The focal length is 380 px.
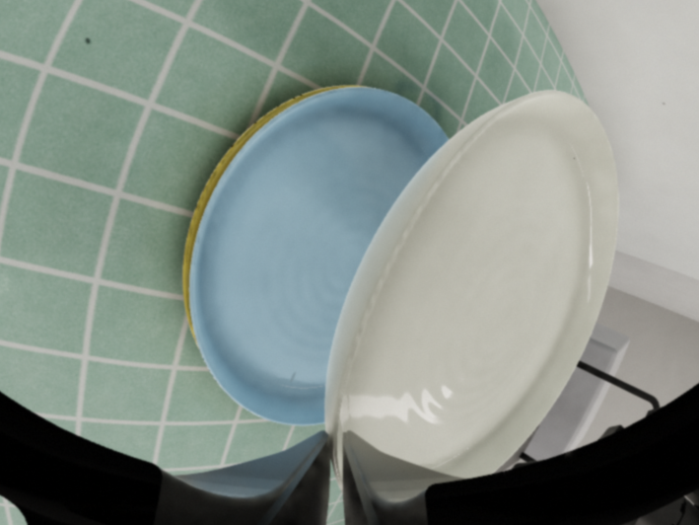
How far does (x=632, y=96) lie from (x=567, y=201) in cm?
34.4

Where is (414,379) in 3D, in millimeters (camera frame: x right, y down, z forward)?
(22, 40, 124)

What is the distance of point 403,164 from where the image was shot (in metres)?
0.210

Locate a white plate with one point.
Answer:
(428, 300)

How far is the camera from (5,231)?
105 mm

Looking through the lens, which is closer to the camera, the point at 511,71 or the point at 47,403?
the point at 47,403

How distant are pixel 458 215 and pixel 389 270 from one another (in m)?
0.029

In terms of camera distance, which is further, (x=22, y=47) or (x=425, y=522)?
(x=22, y=47)

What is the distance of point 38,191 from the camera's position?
111mm

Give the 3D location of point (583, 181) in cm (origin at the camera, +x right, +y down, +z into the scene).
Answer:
(11.4, -3.9, 15.6)

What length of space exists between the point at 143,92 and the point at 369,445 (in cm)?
14.8

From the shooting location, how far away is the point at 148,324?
15.8 cm

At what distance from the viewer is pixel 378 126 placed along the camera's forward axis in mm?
191

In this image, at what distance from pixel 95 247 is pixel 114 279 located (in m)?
0.017

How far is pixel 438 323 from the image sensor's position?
4.76 inches

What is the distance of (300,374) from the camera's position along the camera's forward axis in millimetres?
203

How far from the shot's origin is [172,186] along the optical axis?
0.482ft

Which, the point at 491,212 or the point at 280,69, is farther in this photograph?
the point at 280,69
